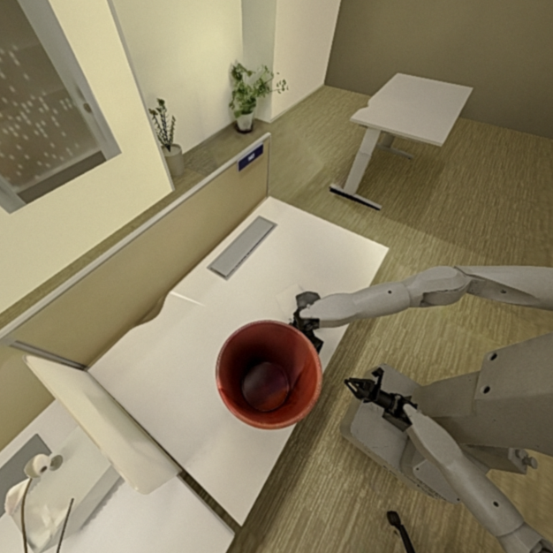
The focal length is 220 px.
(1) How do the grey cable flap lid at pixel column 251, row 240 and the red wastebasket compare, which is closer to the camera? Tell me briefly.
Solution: I'd say the red wastebasket.
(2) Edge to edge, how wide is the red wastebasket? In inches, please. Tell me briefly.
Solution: Just about 11.8 inches.
